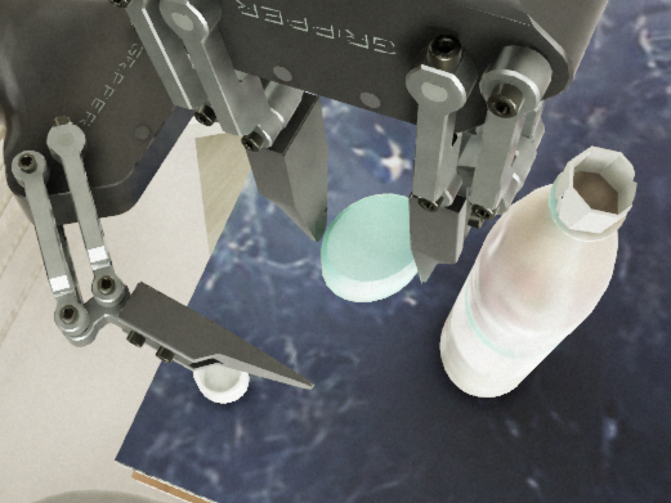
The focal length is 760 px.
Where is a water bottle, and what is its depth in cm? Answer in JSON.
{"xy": [542, 284], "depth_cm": 31.9}
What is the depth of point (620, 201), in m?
0.294
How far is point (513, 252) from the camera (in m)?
0.326
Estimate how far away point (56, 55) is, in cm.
23.7
